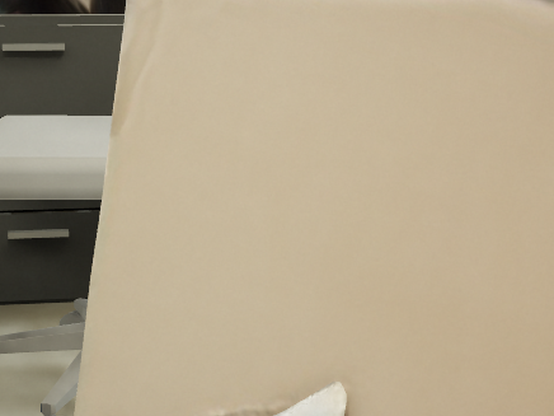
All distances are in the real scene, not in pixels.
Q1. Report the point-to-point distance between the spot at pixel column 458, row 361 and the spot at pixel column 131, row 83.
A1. Around 13.2 centimeters, point to point.

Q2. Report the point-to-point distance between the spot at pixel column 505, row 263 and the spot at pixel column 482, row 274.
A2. Around 0.7 centimeters, point to point.

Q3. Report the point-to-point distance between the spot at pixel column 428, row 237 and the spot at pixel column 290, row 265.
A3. Around 4.3 centimeters, point to point.

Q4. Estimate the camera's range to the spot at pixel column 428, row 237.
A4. Maybe 40.4 centimeters.

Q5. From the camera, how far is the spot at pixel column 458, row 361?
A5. That's 39.9 centimeters.

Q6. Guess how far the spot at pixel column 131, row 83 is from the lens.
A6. The depth is 45.5 centimeters.

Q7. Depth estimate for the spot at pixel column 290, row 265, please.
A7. Roughly 42.6 centimeters from the viewpoint.

